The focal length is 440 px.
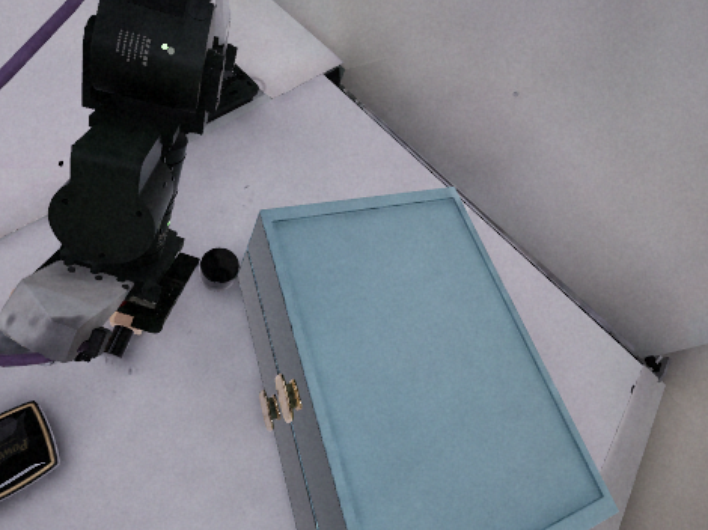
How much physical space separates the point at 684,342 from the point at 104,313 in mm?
812

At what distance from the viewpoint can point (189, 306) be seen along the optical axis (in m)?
0.507

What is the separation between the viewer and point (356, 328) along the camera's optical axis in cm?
39.7

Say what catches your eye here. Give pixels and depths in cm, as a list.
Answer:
- makeup box (463,488): 37.7 cm
- black square compact (0,440): 37.8 cm

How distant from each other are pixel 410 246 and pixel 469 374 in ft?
0.427

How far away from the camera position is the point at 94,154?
0.210 m

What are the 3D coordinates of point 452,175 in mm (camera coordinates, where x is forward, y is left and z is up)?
(794, -172, 167)

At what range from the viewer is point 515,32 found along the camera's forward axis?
574 mm

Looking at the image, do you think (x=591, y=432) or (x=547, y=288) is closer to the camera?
(x=591, y=432)

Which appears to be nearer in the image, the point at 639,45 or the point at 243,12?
the point at 639,45

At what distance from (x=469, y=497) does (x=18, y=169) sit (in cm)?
58.4

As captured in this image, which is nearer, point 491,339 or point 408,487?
point 408,487

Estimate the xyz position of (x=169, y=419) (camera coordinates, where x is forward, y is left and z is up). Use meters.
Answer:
(0.457, 0.193, -0.155)

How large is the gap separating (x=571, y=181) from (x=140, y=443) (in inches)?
25.69

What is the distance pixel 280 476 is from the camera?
1.566 ft

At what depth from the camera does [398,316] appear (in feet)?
1.371

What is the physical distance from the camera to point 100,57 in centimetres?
23.5

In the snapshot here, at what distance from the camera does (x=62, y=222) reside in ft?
0.745
